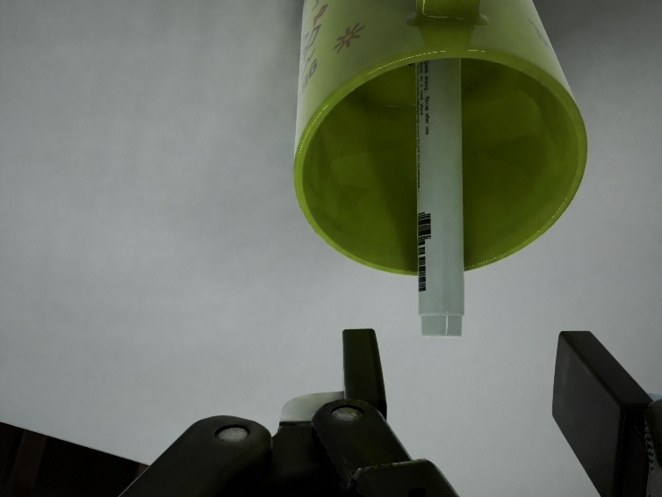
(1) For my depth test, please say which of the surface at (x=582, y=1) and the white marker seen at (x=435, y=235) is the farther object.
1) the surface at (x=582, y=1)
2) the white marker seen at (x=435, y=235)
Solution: 1) the surface at (x=582, y=1)
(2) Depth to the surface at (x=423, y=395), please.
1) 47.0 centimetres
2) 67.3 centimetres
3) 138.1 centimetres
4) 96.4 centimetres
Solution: 1) 47.0 centimetres
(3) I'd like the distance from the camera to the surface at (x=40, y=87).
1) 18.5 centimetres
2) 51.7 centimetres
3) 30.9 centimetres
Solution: 3) 30.9 centimetres
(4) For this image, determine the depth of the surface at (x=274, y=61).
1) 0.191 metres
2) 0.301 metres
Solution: 2) 0.301 metres
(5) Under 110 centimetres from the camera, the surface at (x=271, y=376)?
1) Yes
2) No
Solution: 1) Yes
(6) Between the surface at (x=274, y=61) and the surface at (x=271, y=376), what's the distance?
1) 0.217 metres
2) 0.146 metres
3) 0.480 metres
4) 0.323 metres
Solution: 1) 0.217 metres
